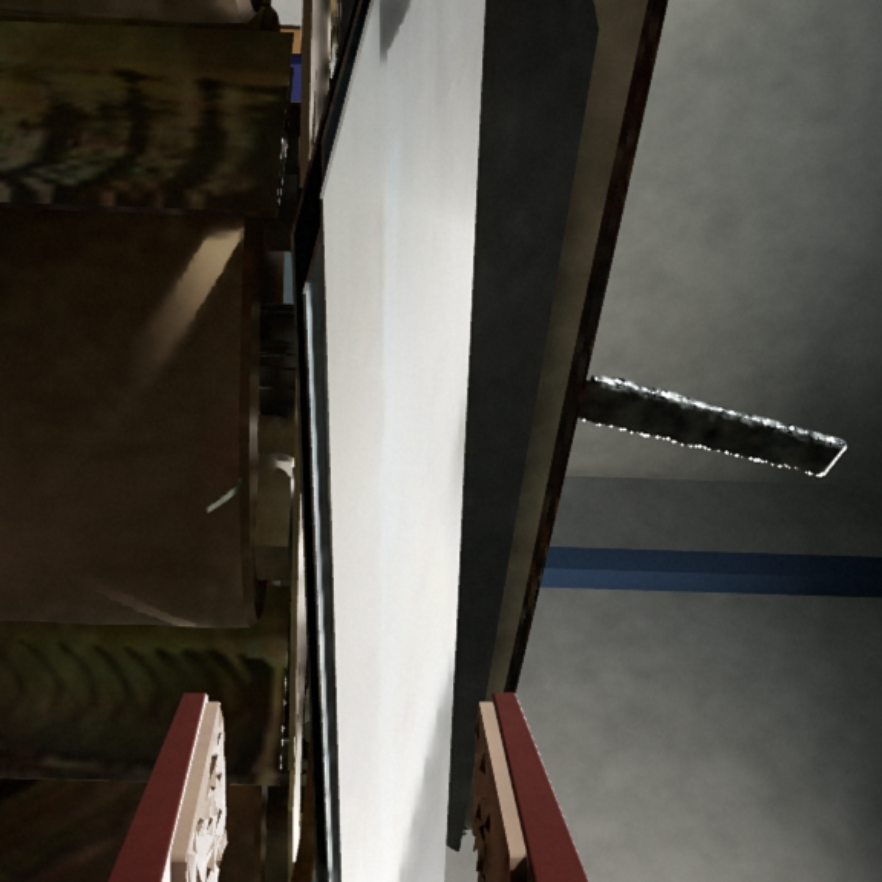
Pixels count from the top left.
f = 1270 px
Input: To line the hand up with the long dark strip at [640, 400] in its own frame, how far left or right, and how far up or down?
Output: Right: 12.6 centimeters and down: 3.8 centimeters
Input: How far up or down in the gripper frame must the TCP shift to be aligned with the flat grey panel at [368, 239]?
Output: Up: 7.6 centimeters
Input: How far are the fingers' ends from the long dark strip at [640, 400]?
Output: About 39.3 centimeters
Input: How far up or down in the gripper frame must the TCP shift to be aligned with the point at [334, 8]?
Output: Up: 12.4 centimeters
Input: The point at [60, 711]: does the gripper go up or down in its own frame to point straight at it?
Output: Down
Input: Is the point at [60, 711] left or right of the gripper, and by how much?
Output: Left: 11.8 centimeters
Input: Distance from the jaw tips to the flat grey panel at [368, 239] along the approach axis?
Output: About 1.3 centimeters
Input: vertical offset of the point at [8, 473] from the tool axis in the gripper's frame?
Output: Down: 2.2 centimeters
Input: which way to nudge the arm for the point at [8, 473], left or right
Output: Left
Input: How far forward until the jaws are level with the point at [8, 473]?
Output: About 21.6 centimeters
